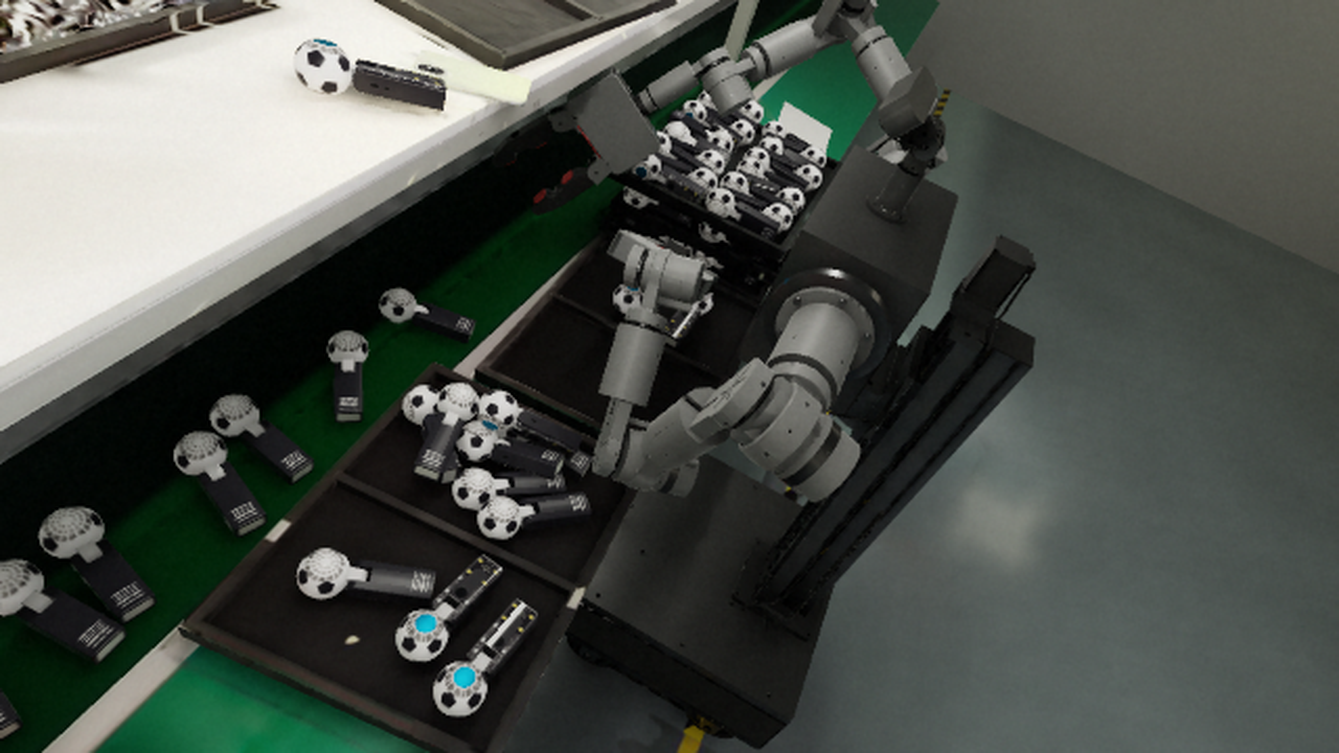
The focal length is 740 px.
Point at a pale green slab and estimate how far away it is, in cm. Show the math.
Pixel: (432, 65)
Edges: (414, 62), (529, 94)
Span in the image = √((529 - 414)² + (94 - 62)²) = 119 px
Real span ≈ 15.9 cm
Depth = focal length · real span / span in the image = 740 · 15.9 / 119 = 98.9 cm
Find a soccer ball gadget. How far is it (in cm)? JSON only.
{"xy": [327, 78], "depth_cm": 88.2}
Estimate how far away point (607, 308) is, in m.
1.580
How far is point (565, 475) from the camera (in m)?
1.250
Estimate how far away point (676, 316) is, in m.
1.566
